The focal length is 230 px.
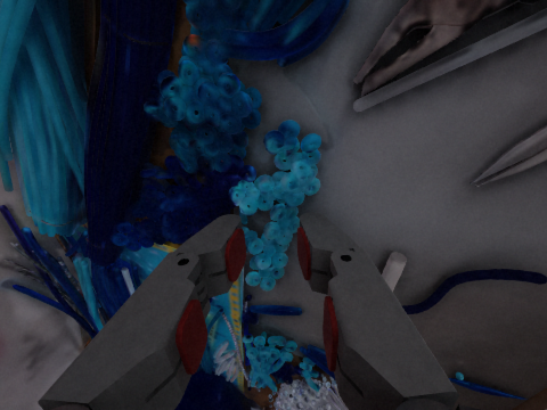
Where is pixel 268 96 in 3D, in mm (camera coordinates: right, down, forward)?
(-2, -74, 161)

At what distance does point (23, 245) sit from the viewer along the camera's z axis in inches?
12.29

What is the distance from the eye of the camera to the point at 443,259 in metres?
0.165

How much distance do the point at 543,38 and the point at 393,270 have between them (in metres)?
0.149

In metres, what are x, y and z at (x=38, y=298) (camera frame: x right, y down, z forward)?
(-0.325, 0.131, 0.353)

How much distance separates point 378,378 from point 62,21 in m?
0.280

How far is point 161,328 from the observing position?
0.307 ft

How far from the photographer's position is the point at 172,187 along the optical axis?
21.6 centimetres

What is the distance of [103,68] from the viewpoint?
17.2 centimetres

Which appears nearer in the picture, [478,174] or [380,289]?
[380,289]

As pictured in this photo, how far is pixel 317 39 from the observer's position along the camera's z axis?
0.129 meters

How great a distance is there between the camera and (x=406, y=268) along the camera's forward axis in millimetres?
181

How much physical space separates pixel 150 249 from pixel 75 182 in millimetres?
99

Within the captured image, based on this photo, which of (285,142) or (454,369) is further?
(454,369)

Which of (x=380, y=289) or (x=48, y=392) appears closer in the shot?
(x=48, y=392)

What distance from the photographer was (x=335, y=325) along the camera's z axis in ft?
0.303

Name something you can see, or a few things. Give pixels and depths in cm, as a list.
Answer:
- blue pipe cleaner flower (220, 101): 15.1 cm
- light blue flower (284, 219): 18.8 cm

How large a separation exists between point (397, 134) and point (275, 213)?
98 mm
